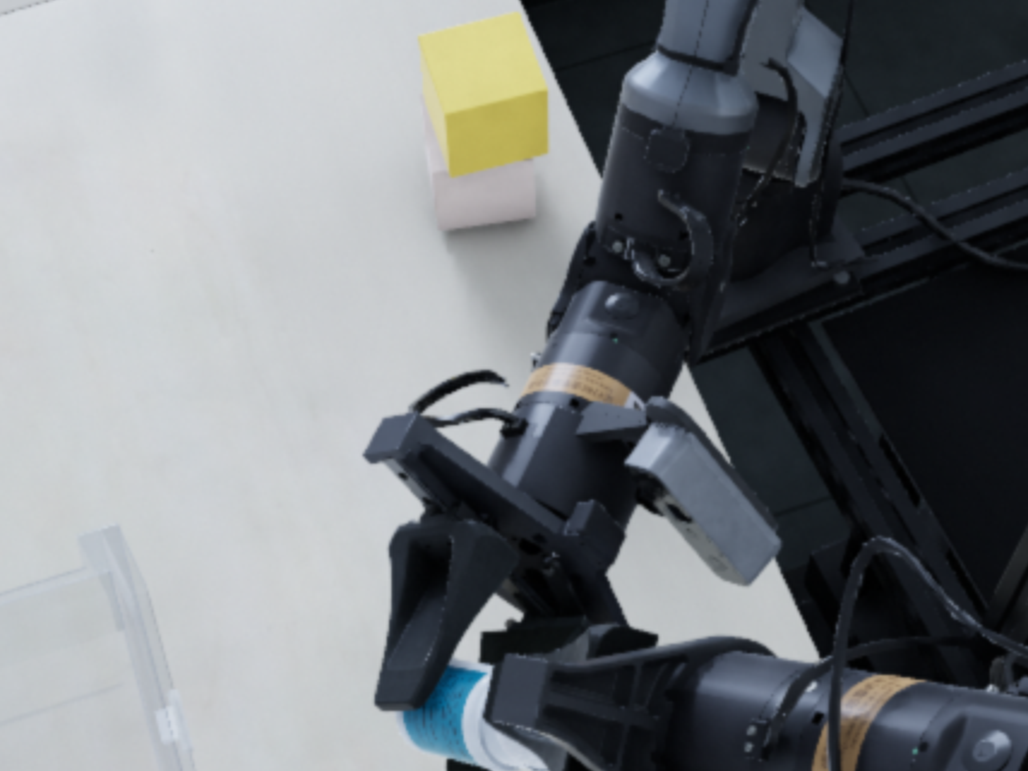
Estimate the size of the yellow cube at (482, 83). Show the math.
Actual size ≈ 8.3 cm
Endpoints: (468, 23), (503, 165)
Size in pixels = sqrt((503 - 468)^2 + (165 - 23)^2) = 146 px
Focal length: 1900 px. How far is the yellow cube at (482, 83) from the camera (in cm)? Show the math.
Distance from the camera = focal length * actual size / size in pixels = 1900 * 8.3 / 146 = 108.0 cm
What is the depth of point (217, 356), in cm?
112.2
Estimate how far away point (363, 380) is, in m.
1.110
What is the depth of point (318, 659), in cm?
102.7
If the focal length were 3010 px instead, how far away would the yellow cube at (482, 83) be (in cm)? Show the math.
Distance from the camera = focal length * actual size / size in pixels = 3010 * 8.3 / 146 = 171.1 cm
